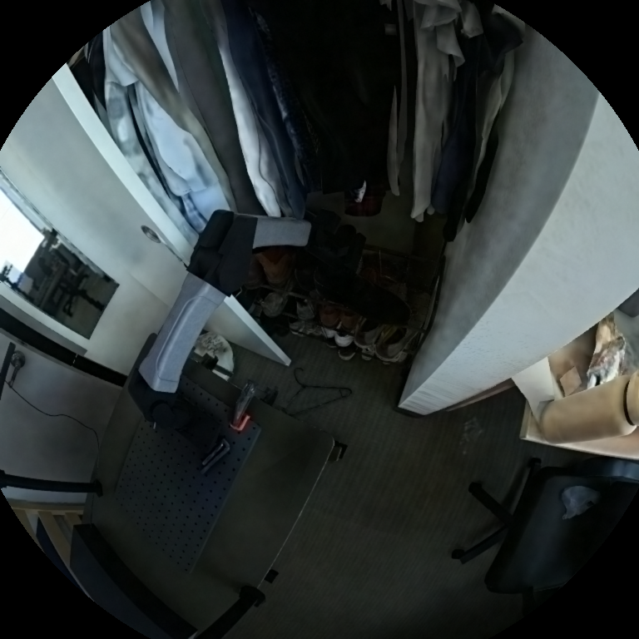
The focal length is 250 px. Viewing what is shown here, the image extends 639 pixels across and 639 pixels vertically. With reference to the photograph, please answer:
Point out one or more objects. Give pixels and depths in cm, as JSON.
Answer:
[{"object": "white closet door", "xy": [83, 189], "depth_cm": 36.8}, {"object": "light blue shirt", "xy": [184, 167], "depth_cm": 38.4}, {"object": "beige water bottle", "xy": [577, 411], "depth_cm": 22.5}, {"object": "dark loafer", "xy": [383, 299], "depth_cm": 70.5}]

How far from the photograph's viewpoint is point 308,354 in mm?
1303

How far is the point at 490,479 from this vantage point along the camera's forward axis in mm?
827

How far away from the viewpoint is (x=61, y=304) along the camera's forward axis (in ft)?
2.480

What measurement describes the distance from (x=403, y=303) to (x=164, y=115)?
0.735 metres

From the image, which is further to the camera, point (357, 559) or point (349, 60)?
point (357, 559)

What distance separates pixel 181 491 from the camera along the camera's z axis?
0.400m

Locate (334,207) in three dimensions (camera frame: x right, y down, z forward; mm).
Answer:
(72, -526, 1089)

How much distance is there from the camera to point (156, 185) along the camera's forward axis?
405mm

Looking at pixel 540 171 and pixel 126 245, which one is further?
pixel 126 245

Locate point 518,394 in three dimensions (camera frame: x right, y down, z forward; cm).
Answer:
(104.8, 39.6, 97.3)

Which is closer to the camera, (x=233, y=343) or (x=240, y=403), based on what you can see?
(x=240, y=403)

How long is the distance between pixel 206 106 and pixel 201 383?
1.967 feet

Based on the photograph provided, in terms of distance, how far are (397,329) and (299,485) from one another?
2.143 ft

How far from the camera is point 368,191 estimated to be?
0.472 m

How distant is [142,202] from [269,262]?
1.459 feet

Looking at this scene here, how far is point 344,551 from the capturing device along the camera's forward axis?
2.656ft

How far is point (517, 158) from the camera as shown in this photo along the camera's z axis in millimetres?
164
